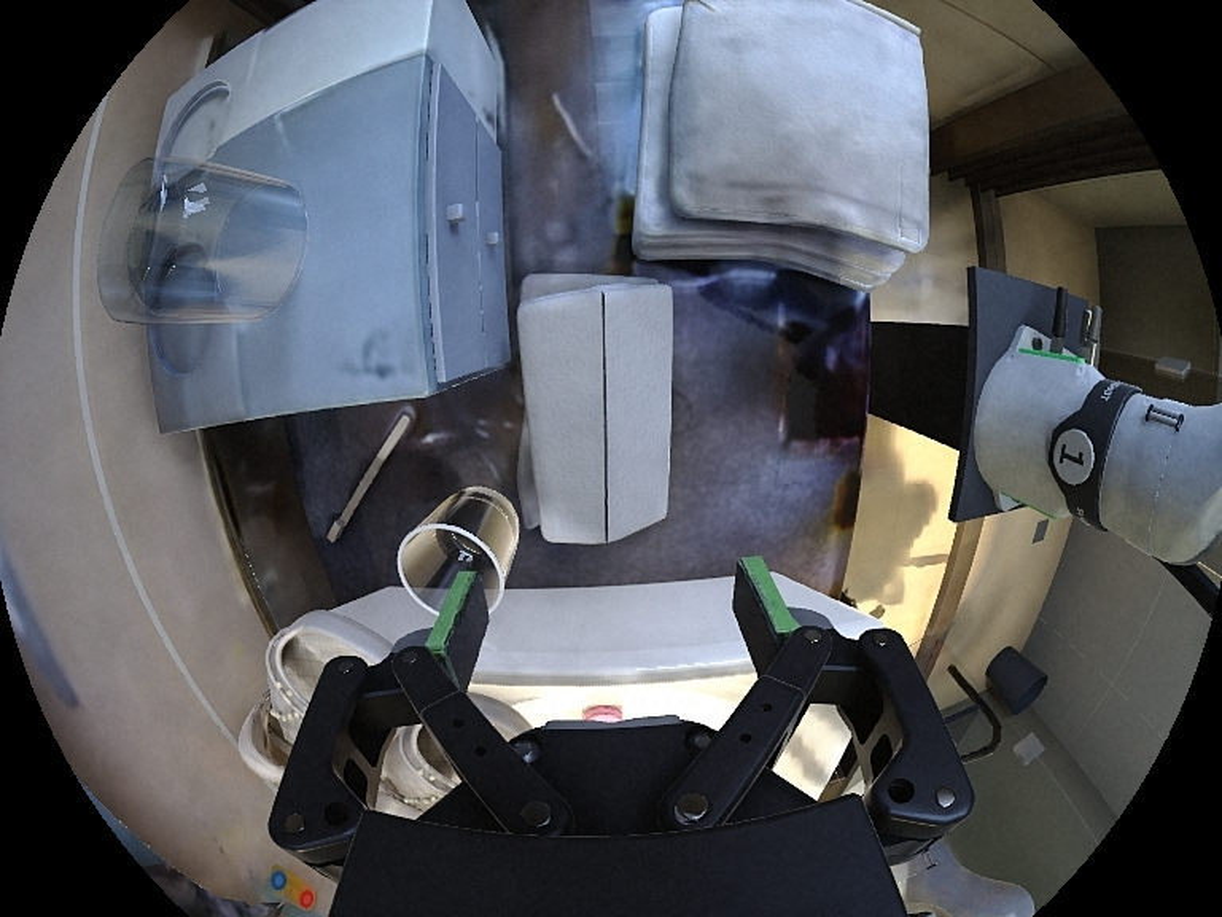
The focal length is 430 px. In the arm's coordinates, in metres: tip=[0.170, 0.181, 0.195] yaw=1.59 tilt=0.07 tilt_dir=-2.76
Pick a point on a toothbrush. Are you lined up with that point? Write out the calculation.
Toothbrush: pixel (341, 524)
Spot straight below the gripper: (610, 473)
Offset right in the image ≈ -0.244 m
Offset up in the image ≈ -0.054 m
Image right, in the arm's axes = (cos(yaw), sin(yaw)) = (cos(1.59), sin(1.59)) = (-0.019, 1.000)
Image up, in the arm's axes = (-sin(yaw), cos(yaw)) = (-1.000, -0.019)
Move = offset right × image right + offset up × image up = -0.244 × (-0.019, 1.000) + (-0.054) × (-1.000, -0.019) = (0.059, -0.243) m
Goal = tip + move = (0.170, 0.181) + (0.059, -0.243) = (0.229, -0.062) m
Distance to move = √(0.059² + (-0.243)²) = 0.250 m
Lined up (within 0.02 m)? 0.250 ≥ 0.02, so no
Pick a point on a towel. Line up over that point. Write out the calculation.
Towel: pixel (770, 142)
Spot straight below the gripper: (610, 473)
Offset right in the image ≈ 0.099 m
Offset up in the image ≈ 0.192 m
Image right, in the arm's axes = (cos(yaw), sin(yaw)) = (cos(1.59), sin(1.59)) = (-0.019, 1.000)
Image up, in the arm's axes = (-sin(yaw), cos(yaw)) = (-1.000, -0.019)
Move = offset right × image right + offset up × image up = 0.099 × (-0.019, 1.000) + 0.192 × (-1.000, -0.019) = (-0.194, 0.095) m
Goal = tip + move = (0.170, 0.181) + (-0.194, 0.095) = (-0.024, 0.276) m
Distance to move = √((-0.194)² + 0.095²) = 0.216 m
Lined up to begin with (within 0.02 m)? 0.216 ≥ 0.02, so no
